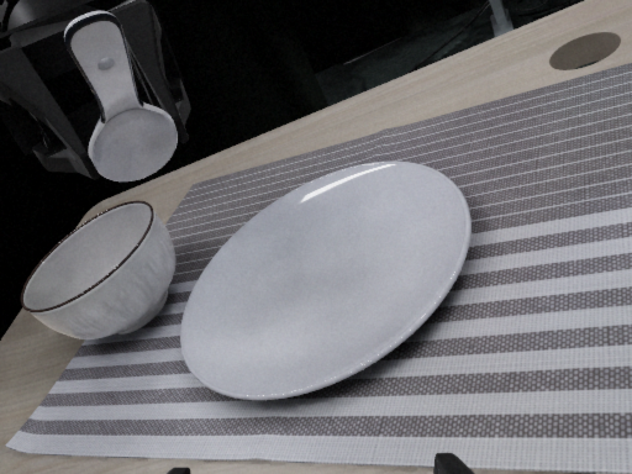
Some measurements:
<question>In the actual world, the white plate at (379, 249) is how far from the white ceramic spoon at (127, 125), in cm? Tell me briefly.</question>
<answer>roughly 17.5 cm</answer>
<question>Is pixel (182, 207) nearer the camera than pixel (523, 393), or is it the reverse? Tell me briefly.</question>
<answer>I'd say pixel (523, 393).</answer>
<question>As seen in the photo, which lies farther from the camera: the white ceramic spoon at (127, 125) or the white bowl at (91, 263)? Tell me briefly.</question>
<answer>The white bowl is farther.</answer>
